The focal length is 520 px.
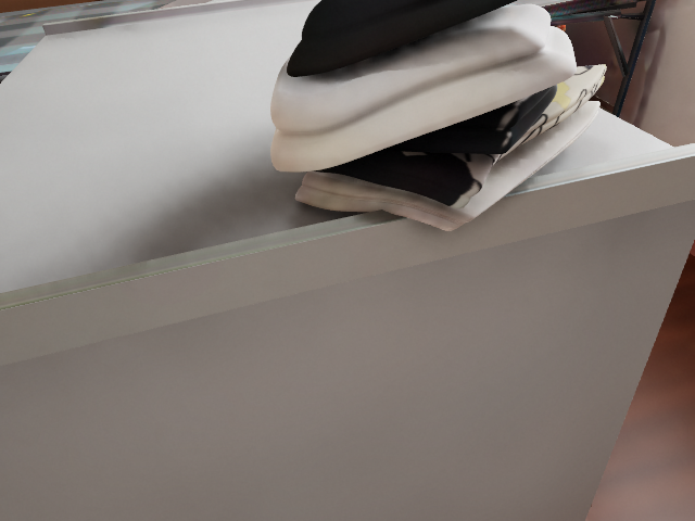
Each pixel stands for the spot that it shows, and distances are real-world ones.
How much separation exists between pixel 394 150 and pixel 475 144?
1.89 inches

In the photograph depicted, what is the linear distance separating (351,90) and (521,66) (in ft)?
0.291

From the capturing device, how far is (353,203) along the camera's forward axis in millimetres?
322

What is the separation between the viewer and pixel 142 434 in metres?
0.336

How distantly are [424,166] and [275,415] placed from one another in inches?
7.94

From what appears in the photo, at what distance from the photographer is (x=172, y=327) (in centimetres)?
29.5

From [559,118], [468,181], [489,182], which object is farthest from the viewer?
[559,118]

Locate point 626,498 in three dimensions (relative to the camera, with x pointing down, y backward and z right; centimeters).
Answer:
(41.7, -90.1, 48.7)

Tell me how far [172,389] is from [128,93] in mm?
404

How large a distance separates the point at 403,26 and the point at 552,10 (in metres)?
1.172

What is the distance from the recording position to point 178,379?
1.045 ft

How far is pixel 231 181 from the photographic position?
1.276 feet

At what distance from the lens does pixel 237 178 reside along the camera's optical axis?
39.3 cm

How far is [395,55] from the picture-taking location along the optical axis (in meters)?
0.284

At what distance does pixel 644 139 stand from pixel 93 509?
48.7 cm

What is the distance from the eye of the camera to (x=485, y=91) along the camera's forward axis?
249 mm

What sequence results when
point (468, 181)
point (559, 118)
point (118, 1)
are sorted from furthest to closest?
point (118, 1)
point (559, 118)
point (468, 181)

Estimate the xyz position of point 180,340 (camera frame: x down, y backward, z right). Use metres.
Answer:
(0.047, -0.302, -0.098)

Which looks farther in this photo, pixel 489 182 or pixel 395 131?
pixel 489 182

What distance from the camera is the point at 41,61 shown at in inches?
29.34

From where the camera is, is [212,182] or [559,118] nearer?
[559,118]

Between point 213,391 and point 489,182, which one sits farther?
point 213,391

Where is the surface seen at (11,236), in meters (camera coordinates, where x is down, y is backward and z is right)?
(-0.017, -0.349, -0.228)
